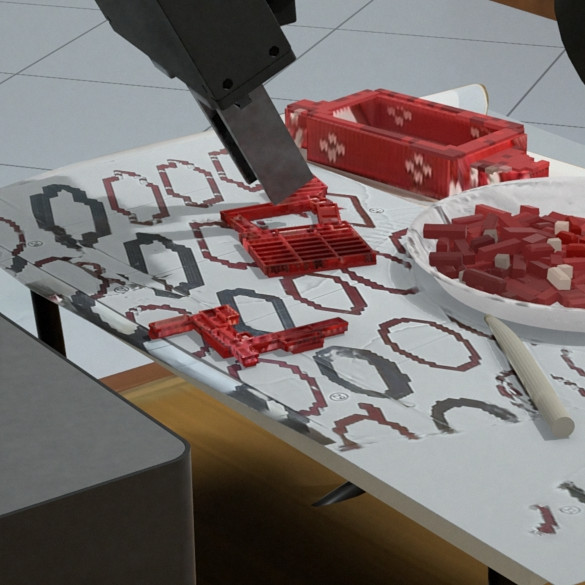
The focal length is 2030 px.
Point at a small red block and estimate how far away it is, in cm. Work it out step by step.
Position in the image: (456, 260)
Edges: (429, 259), (462, 259)
Span in the image = 462 − 429 = 33 px
Physical span ≈ 1.6 cm
Distance = focal length × physical span / span in the image = 2030 × 1.6 / 33 = 98.4 cm
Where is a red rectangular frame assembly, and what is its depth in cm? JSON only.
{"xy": [455, 140], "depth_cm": 113.7}
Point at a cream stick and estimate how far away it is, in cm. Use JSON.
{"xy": [563, 421], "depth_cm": 81.6}
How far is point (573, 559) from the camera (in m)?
0.73
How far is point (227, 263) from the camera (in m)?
1.00
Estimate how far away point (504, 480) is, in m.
0.79
